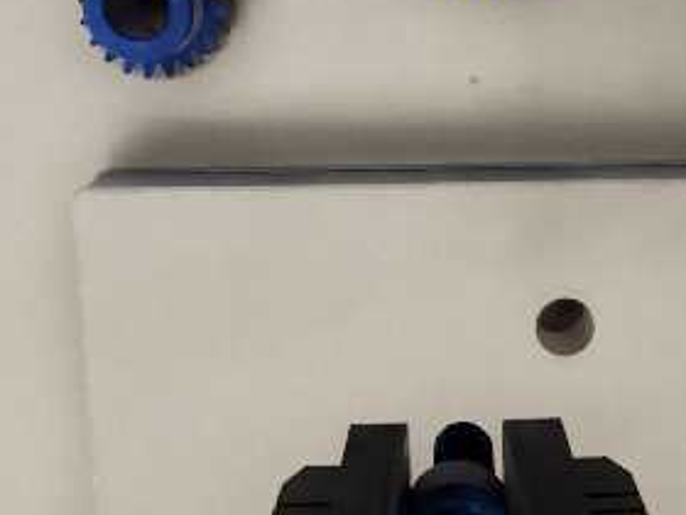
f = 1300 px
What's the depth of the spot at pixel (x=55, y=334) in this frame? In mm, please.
220 mm
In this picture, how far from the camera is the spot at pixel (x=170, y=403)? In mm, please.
206 mm
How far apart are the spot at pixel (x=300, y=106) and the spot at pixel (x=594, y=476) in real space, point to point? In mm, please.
89 mm
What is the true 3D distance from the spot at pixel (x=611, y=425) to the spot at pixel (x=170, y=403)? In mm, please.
69 mm
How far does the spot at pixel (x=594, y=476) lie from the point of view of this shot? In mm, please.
142 mm
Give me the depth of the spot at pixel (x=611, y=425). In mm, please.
202 mm
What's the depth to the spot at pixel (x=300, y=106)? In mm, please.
209 mm
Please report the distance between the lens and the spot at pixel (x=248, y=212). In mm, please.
199 mm
